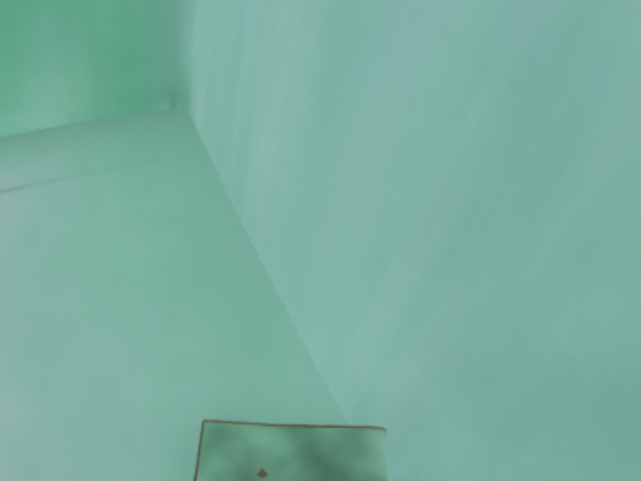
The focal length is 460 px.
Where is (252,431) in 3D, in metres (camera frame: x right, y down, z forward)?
(-0.019, 0.053, 0.119)

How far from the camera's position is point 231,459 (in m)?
0.11

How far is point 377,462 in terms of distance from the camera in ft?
0.37

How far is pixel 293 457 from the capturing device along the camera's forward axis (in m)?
0.11

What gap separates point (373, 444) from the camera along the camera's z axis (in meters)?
0.12

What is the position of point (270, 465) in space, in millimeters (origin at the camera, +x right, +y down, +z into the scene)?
(-14, 60, 113)

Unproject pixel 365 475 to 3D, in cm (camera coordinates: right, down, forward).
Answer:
(1.1, 6.2, 11.0)

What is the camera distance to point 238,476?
111 mm

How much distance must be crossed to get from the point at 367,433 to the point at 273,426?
2.6 cm

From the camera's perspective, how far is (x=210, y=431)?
0.12 metres

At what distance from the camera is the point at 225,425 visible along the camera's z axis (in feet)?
0.40

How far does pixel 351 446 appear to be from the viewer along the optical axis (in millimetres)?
116

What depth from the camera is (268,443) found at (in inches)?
4.61
